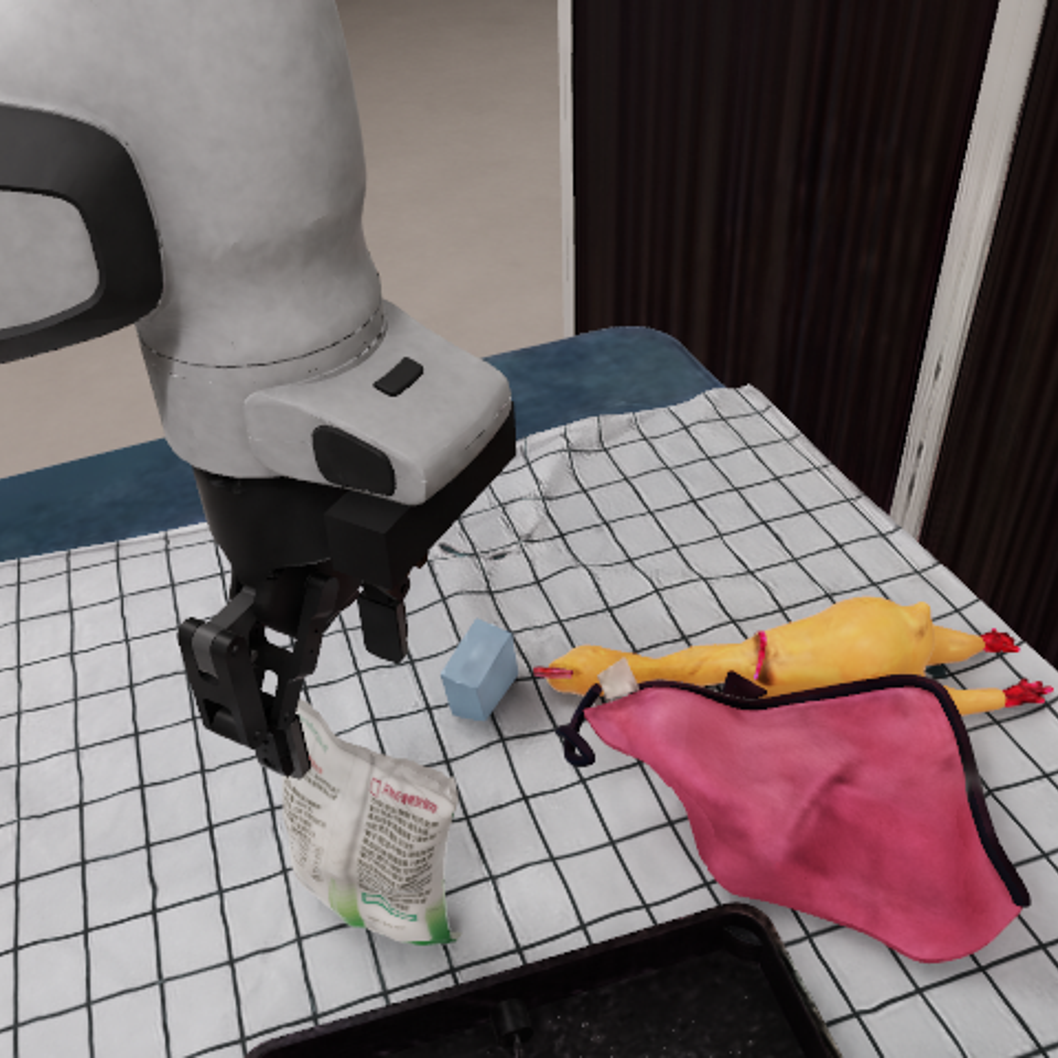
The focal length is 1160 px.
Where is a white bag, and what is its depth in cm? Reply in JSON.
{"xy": [386, 871], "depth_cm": 58.0}
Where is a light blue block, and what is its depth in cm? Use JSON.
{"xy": [468, 688], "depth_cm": 72.8}
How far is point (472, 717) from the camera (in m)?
0.766
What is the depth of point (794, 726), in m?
0.717
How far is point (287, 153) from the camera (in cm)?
34.6
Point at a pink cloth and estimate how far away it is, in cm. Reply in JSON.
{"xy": [873, 810], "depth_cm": 67.3}
